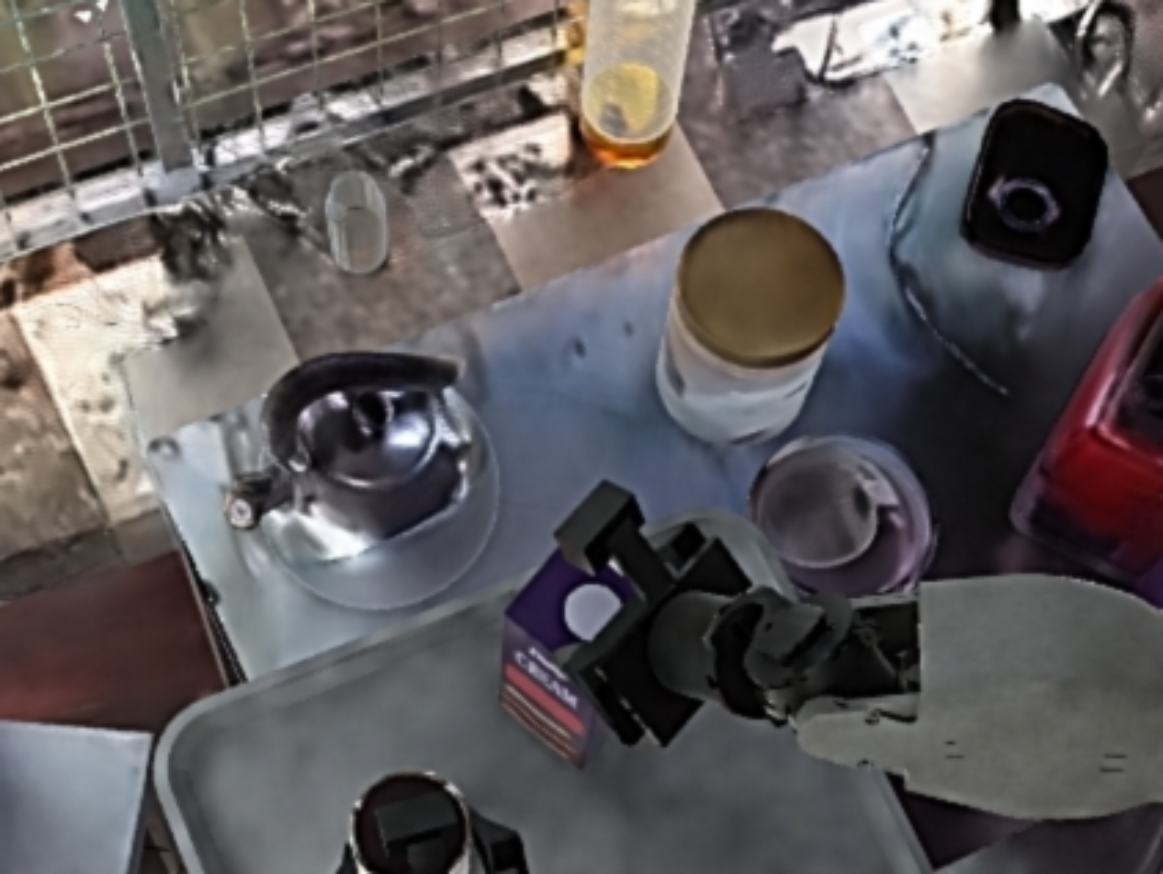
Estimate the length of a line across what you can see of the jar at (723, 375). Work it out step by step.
Actual size ≈ 11.9 cm
Opposite edges: (658, 353), (802, 402)
Size in pixels = √((802 − 658)² + (402 − 353)²) = 152 px
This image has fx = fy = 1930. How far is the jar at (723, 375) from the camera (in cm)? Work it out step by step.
Depth = focal length × actual size ÷ size in pixels = 1930 × 11.9 ÷ 152 = 151.1 cm
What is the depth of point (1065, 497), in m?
1.479
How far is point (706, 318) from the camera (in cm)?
140.8
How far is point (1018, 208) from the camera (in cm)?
165.6
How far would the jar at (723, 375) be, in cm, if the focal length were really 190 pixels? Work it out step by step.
Depth = focal length × actual size ÷ size in pixels = 190 × 11.9 ÷ 152 = 14.9 cm
